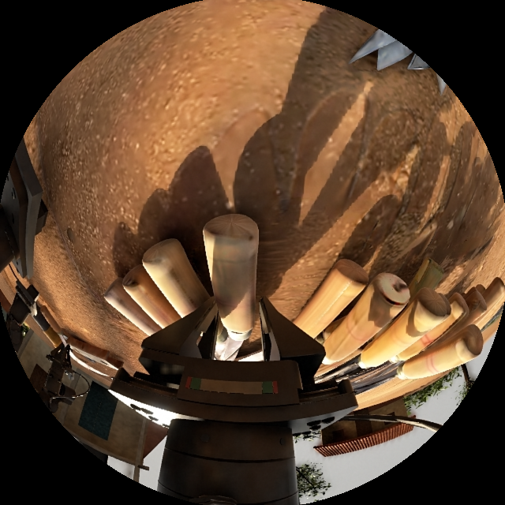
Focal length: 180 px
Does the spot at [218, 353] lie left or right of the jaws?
My answer: left.
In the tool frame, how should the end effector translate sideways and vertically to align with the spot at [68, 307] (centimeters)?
Go 41.0 cm left and 11.1 cm down.
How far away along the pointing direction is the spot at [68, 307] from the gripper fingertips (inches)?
Roughly 1.9 in ahead of the tips.
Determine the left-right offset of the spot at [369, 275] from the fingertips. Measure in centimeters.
That's 12.1 cm right.
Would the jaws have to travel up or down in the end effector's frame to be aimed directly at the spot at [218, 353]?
Shift down.
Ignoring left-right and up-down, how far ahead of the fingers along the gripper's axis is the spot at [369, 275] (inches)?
Around 0.3 in forward.
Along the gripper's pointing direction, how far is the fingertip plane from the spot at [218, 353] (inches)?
0.6 in more.
